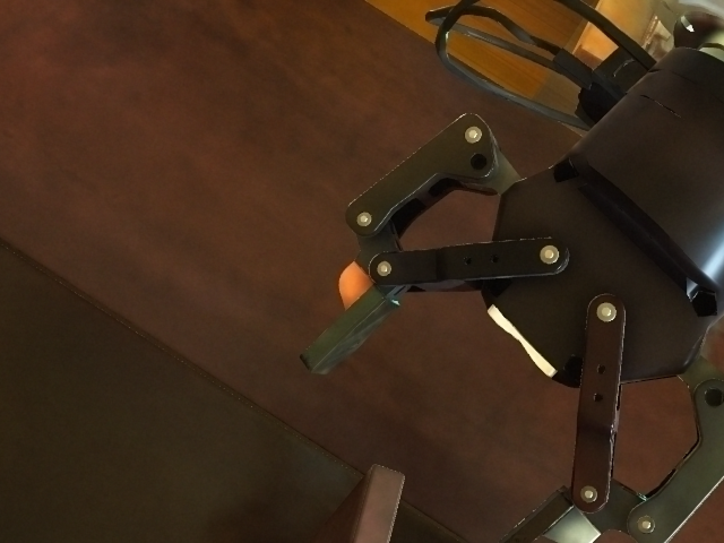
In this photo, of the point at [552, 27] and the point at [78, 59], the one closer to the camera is the point at [78, 59].
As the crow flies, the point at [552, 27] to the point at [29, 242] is 168 cm.
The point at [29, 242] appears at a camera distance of 51 cm.
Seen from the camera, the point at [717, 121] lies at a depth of 27 cm.
